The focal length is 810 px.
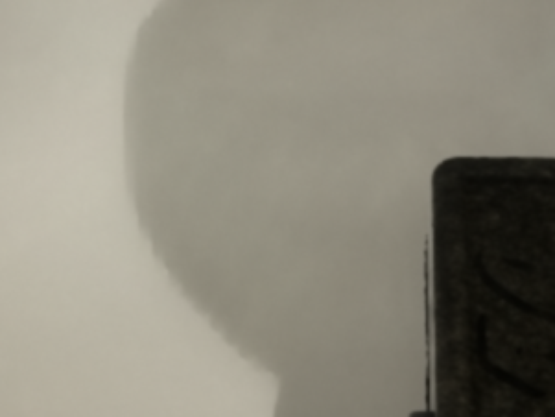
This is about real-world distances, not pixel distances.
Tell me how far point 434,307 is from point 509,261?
2.0cm

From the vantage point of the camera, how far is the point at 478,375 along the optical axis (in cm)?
15.7

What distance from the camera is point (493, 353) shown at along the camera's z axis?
15.8cm

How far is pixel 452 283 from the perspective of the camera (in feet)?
0.552

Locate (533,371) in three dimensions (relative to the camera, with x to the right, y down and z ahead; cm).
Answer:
(5.1, 3.2, 15.5)

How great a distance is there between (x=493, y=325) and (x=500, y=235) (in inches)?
0.91

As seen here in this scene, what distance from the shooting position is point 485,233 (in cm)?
17.6

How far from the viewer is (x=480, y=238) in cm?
17.6

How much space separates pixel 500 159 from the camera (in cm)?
18.7

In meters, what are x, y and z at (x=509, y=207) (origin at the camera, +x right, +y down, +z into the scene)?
(0.053, 0.000, 0.180)

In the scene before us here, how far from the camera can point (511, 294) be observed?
0.166 meters

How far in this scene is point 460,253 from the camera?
172 millimetres

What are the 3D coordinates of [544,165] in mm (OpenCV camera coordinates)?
(63, -10, 184)

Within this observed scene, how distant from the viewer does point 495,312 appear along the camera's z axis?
0.164 meters
